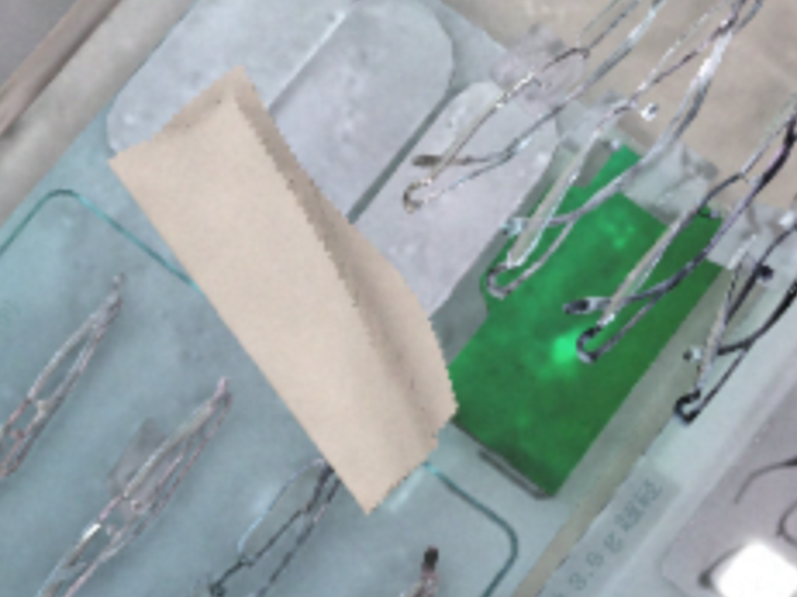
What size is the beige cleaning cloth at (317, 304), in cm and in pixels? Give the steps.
Actual size: about 14.7 cm
Edge pixels: (176, 114), (427, 453)
Apparent size = sqrt((427 - 176)^2 + (453 - 114)^2) = 422 px
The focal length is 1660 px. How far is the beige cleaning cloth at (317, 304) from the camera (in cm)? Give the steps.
Distance from the camera = focal length * actual size / apparent size = 1660 * 14.7 / 422 = 57.8 cm
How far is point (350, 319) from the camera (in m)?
0.56
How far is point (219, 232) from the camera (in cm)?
56.0
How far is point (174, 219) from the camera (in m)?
0.56
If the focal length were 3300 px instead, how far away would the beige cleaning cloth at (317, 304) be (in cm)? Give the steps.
Distance from the camera = focal length * actual size / apparent size = 3300 * 14.7 / 422 = 115.0 cm
